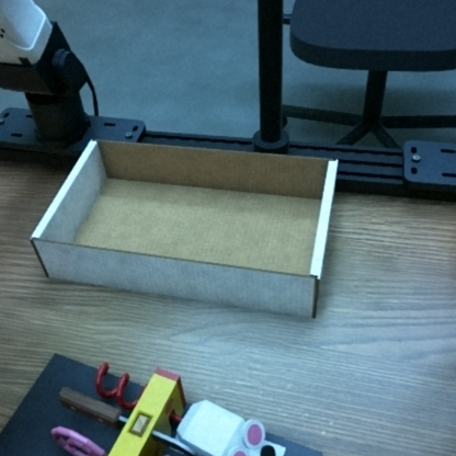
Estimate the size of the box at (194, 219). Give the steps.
Actual span ≈ 28.0 cm
Edge pixels: (54, 198), (327, 239)
Span in pixels = √((327 - 54)² + (239 - 198)²) = 276 px
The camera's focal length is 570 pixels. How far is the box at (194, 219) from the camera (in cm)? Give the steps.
Distance = focal length · actual span / span in pixels = 570 · 28.0 / 276 = 57.8 cm
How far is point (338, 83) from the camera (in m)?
2.11
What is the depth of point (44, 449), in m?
0.47
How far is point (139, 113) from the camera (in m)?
2.12
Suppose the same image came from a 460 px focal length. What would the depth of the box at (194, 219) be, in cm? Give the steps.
Distance = focal length · actual span / span in pixels = 460 · 28.0 / 276 = 46.7 cm
